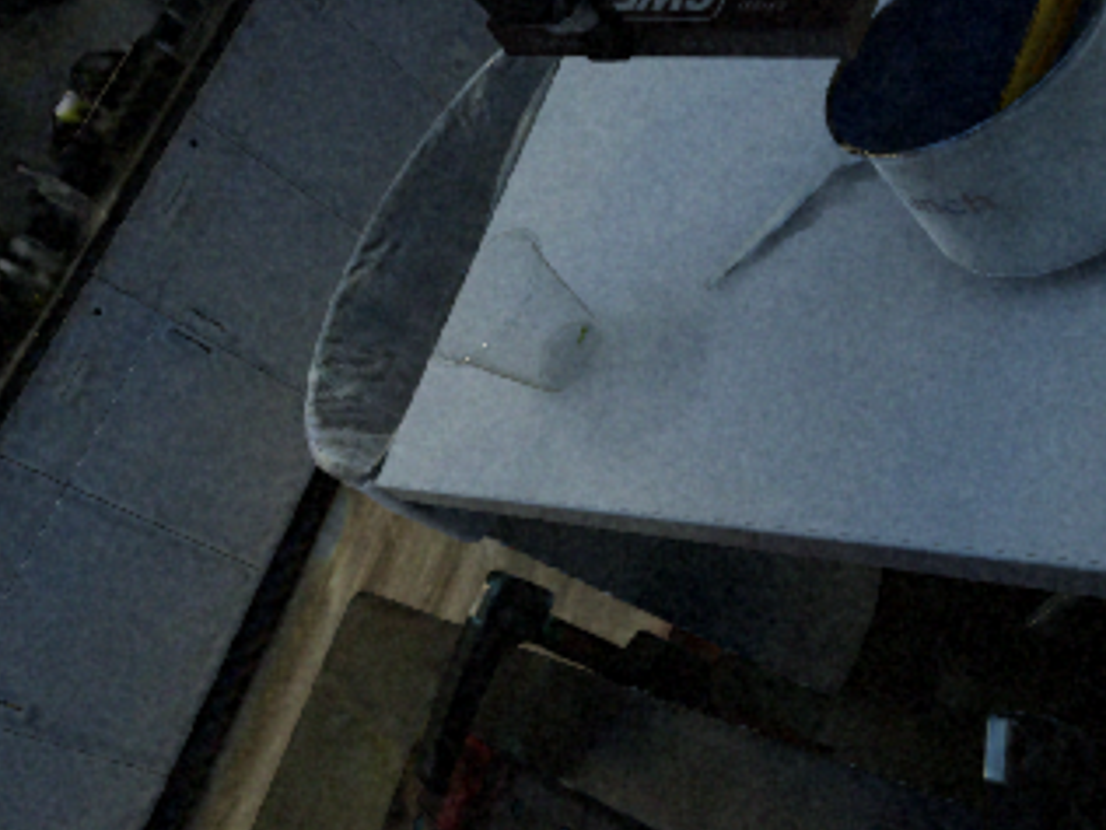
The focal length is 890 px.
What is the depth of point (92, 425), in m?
1.967
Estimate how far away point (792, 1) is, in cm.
31.8
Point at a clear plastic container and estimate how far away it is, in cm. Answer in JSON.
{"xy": [474, 323], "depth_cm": 56.8}
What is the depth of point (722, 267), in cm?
48.6
